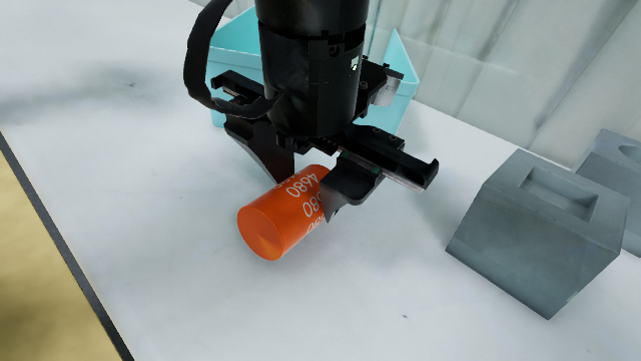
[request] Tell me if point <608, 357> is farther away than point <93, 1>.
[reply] No.
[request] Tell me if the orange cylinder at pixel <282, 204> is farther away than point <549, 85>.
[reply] No.
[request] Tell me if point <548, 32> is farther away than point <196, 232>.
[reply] Yes.
